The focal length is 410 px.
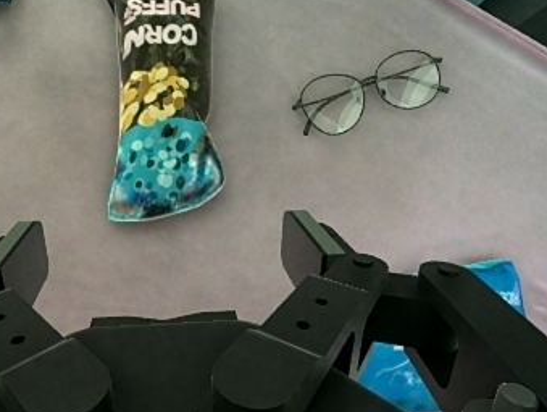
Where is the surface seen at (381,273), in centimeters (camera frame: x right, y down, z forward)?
(2.4, 1.6, 10.5)

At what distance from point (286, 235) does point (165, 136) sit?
0.584ft

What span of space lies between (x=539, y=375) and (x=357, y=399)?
0.102 ft

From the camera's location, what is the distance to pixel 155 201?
0.953 feet

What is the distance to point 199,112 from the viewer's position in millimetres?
306

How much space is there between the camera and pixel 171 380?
66 mm

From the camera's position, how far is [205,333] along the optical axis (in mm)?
78

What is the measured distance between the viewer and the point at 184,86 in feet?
0.974

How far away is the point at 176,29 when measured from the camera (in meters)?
0.297

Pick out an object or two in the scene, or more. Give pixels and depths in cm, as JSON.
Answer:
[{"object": "wire frame glasses", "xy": [409, 78], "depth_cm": 37.5}]

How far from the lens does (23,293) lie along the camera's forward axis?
107mm

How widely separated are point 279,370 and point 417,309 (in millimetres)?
57

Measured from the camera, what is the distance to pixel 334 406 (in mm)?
66

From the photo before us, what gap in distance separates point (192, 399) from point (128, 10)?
0.316 meters

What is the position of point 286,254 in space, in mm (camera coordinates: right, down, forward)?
(2, 17, 148)

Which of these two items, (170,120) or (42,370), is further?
(170,120)
